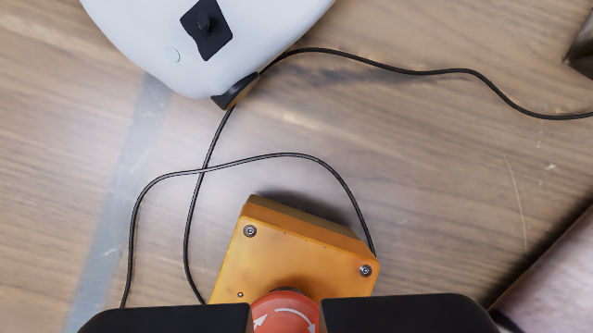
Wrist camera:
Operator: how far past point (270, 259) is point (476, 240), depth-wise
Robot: 71mm
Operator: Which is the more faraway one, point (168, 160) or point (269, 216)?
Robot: Point (168, 160)
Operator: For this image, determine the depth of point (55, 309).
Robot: 239mm
